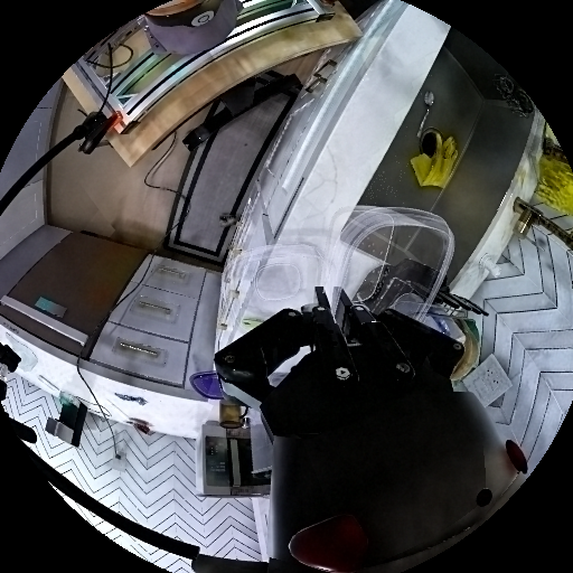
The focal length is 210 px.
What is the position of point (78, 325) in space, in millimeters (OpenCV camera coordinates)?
(-819, 152, 542)

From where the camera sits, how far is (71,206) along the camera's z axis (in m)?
0.826

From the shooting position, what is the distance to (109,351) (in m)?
0.553

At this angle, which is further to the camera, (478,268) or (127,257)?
(127,257)

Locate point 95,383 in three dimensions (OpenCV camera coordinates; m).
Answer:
(-0.696, 0.353, 0.493)

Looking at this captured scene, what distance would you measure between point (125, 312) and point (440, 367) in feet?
3.236

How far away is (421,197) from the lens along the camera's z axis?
52.8cm

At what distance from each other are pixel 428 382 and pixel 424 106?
691 mm

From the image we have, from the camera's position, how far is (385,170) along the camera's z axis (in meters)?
0.470

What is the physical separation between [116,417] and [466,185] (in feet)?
5.924

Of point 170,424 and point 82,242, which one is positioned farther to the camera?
point 82,242

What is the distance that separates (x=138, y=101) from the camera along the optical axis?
0.220m

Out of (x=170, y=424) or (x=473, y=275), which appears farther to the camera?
(x=170, y=424)

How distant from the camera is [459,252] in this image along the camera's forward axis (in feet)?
1.471

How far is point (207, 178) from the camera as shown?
0.986m

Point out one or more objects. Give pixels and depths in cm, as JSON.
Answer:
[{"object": "drawer", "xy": [158, 355], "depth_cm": 66.4}, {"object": "black grey angular stand", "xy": [83, 409], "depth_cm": 60.4}, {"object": "dish rack", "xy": [444, 299], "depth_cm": 26.1}]

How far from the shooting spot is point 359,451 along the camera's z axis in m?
0.033

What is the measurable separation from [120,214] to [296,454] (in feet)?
4.865
